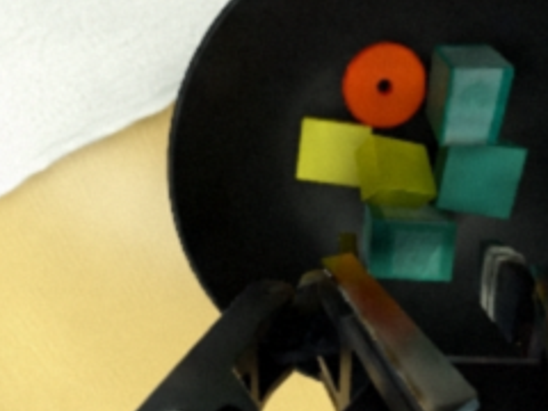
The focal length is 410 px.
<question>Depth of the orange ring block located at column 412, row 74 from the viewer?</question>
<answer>0.173 m</answer>
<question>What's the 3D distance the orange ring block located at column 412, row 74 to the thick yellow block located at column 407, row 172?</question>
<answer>0.043 m</answer>
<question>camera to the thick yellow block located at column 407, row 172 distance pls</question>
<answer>0.171 m</answer>
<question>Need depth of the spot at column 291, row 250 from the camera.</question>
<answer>0.208 m</answer>
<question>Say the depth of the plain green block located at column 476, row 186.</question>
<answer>0.168 m</answer>
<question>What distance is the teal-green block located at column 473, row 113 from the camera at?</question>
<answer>0.151 m</answer>
